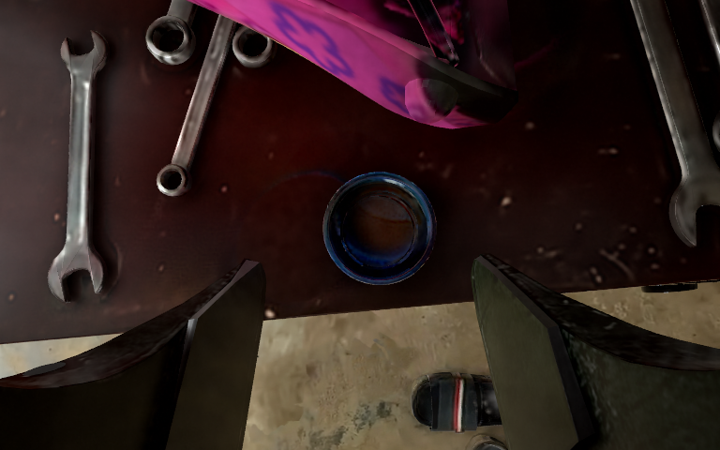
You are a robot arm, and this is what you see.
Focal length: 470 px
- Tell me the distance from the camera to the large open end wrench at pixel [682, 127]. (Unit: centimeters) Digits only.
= 18.9
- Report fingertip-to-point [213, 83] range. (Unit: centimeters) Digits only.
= 10.6
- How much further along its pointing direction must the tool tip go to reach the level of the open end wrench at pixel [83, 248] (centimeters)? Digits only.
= 3.0
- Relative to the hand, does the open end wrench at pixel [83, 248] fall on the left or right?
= left
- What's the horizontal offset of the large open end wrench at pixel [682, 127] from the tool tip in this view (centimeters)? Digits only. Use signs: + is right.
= +13.0
